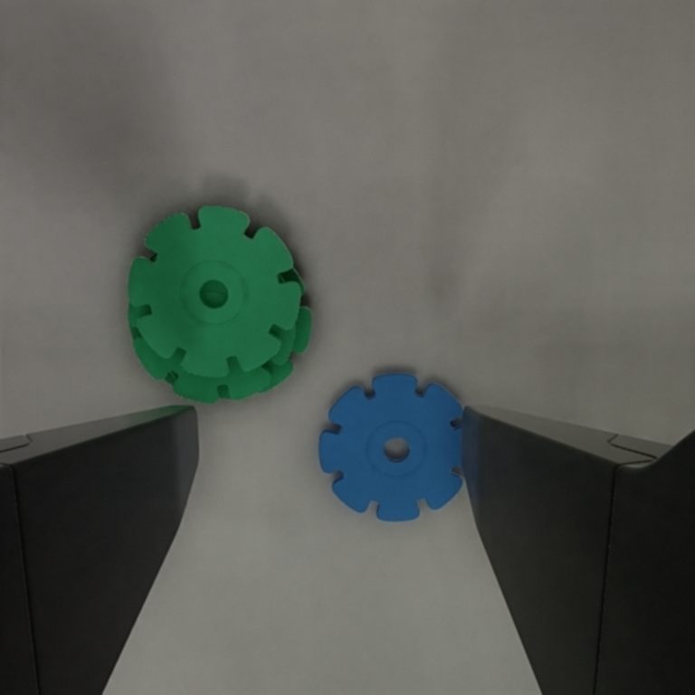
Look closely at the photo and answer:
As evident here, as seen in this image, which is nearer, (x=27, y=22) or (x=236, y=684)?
(x=27, y=22)

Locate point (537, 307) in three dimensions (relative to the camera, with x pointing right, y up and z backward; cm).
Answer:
(3.9, 0.8, -13.1)

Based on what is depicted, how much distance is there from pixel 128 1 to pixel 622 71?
0.095 m

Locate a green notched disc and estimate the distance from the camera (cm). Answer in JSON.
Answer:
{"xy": [168, 283], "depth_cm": 12.2}

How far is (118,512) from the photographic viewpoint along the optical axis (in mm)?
78

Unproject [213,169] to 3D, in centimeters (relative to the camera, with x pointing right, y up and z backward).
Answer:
(-2.7, 3.5, -12.5)

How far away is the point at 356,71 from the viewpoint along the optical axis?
0.398ft

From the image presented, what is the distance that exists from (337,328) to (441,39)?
0.060 metres

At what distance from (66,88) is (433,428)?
10.0cm

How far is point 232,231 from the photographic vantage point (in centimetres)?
12.0

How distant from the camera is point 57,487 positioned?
0.065 metres

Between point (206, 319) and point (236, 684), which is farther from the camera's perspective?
point (236, 684)

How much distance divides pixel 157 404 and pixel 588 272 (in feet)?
0.310

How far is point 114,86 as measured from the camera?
0.399ft

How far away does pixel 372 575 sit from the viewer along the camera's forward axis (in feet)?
0.469

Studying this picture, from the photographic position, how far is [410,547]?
0.142 metres

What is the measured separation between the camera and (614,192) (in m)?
0.126
